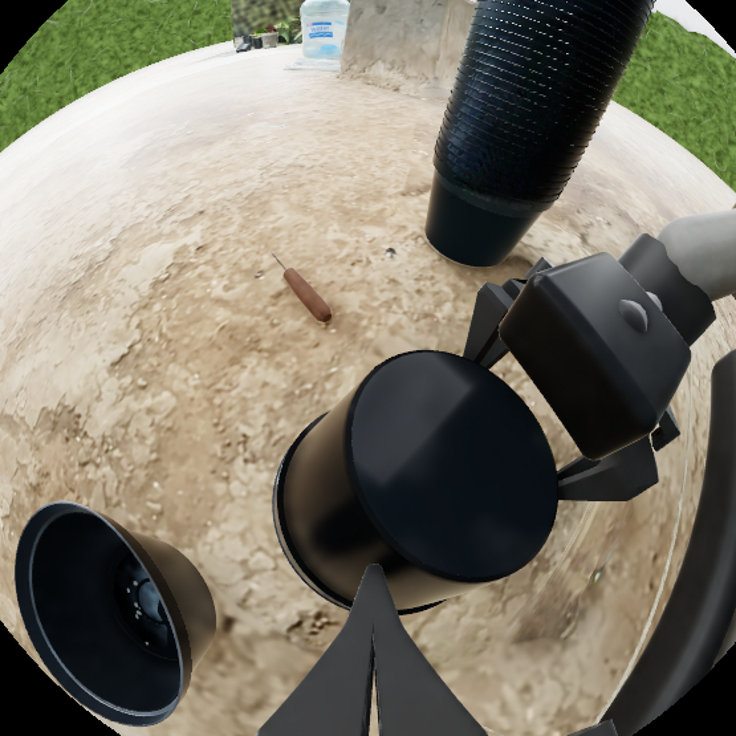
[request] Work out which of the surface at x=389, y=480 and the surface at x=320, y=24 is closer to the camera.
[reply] the surface at x=389, y=480
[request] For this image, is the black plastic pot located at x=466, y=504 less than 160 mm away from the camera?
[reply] yes
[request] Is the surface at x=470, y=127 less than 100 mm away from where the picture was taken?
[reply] no
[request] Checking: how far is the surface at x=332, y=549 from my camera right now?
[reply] 118 mm
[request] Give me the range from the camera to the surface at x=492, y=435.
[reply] 135 mm
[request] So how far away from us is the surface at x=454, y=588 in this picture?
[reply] 95 mm
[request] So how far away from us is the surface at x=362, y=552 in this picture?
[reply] 104 mm
